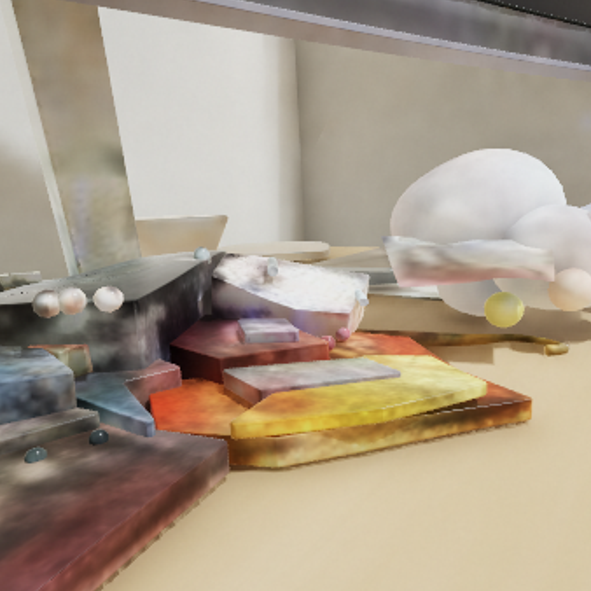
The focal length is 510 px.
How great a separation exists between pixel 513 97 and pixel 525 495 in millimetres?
456

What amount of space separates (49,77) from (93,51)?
19 mm

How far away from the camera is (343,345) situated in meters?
0.14

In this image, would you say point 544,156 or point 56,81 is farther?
point 544,156

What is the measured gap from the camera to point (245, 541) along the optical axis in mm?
71

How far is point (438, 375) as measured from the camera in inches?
4.06

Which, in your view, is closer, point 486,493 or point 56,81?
point 486,493

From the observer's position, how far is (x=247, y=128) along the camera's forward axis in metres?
0.53

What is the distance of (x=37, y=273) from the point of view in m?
0.20

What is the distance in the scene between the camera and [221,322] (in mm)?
140

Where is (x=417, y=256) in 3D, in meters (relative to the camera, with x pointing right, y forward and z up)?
(0.036, 0.151, 0.012)

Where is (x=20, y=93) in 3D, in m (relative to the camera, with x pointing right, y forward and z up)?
(-0.190, 0.350, 0.140)

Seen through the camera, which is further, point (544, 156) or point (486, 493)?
point (544, 156)

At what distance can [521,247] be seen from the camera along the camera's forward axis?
5.73 inches

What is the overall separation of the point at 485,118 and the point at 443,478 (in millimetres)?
457

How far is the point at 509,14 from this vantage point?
177mm

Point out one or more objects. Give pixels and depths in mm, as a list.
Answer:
- yellow slab (418, 387): 97 mm
- white round toy (497, 229): 152 mm

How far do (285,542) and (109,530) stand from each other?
0.02 m
